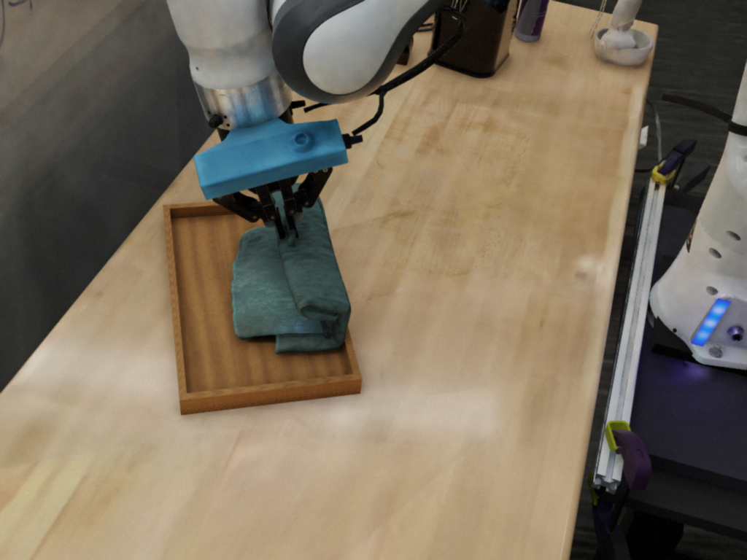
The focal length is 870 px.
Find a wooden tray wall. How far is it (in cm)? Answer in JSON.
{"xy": [319, 387], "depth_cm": 92.1}
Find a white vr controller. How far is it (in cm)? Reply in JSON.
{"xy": [615, 49], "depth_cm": 147.4}
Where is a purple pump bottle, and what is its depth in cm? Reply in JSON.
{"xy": [535, 20], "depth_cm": 150.1}
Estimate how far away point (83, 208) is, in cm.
125.5
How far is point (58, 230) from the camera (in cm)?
120.4
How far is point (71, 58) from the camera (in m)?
1.11
